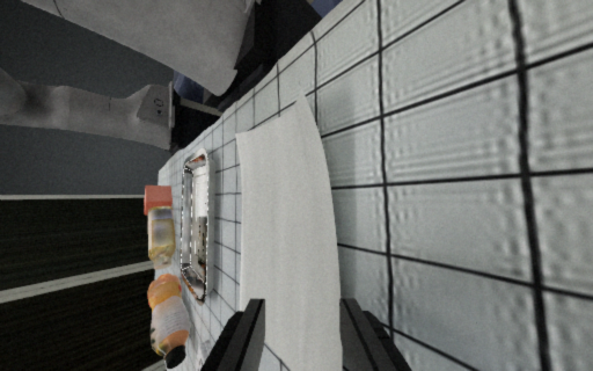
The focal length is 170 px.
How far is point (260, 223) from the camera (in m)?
0.186
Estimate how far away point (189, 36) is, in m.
0.179
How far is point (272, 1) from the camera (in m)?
0.210
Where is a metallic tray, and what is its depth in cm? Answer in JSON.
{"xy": [200, 224], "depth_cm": 34.1}
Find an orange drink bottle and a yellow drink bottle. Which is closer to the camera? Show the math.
Orange drink bottle: at (170, 302), depth ≈ 38.2 cm
Yellow drink bottle: at (165, 233), depth ≈ 50.3 cm
Compare the depths: 38.2 < 50.3
Answer: orange drink bottle
